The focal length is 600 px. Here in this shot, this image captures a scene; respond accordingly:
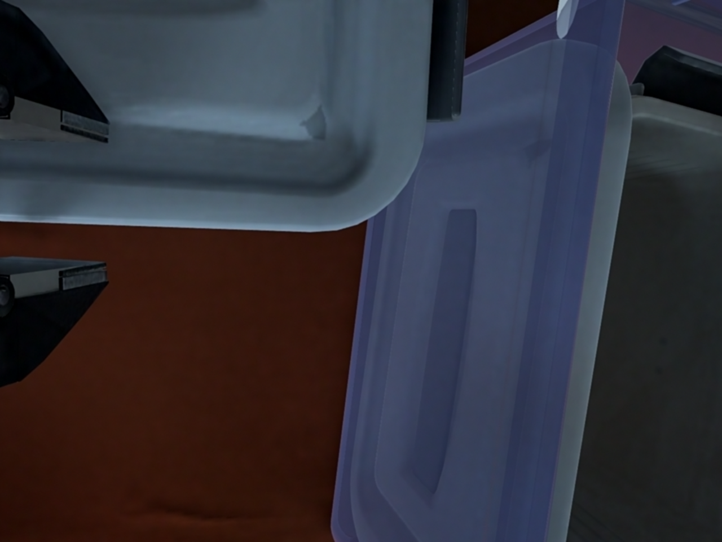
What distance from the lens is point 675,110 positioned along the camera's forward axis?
0.251 m

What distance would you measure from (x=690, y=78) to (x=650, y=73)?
0.074ft

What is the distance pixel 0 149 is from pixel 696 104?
0.276 m

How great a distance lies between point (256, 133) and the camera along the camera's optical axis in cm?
18.7

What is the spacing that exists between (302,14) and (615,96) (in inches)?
3.95

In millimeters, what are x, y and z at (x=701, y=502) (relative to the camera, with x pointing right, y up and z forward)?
(188, -128, 333)

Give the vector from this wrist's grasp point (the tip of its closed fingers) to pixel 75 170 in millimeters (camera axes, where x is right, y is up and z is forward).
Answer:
(1, 10, 10)

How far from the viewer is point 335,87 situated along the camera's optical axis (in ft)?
0.649

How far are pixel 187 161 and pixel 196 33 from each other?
0.036 meters

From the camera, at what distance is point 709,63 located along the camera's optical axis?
0.244 meters

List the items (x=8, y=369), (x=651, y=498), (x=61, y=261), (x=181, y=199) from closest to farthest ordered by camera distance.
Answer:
1. (x=8, y=369)
2. (x=61, y=261)
3. (x=181, y=199)
4. (x=651, y=498)

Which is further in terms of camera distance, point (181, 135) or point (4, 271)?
point (181, 135)

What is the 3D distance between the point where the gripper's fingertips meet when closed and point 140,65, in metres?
0.045

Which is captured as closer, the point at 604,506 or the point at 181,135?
the point at 181,135

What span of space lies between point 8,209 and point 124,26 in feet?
0.193

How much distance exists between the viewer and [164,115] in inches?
6.87

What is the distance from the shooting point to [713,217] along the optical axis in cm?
33.9

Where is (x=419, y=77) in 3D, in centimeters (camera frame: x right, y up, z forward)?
(2.0, 6.5, 20.1)

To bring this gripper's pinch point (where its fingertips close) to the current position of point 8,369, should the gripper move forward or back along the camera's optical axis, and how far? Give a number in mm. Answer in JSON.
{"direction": "back", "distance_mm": 36}

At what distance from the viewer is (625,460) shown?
1.231ft

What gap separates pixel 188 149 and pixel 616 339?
0.309m

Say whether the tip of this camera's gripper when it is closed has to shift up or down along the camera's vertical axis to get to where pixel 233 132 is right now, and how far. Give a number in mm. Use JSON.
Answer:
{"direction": "up", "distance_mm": 24}

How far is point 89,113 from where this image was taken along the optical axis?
0.477ft

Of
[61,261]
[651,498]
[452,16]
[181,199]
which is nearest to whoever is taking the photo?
[61,261]

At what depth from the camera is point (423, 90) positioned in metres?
0.203

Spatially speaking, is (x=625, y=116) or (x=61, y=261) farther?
(x=625, y=116)

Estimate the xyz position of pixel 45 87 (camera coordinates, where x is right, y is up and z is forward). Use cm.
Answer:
(-6.7, 3.9, 12.8)
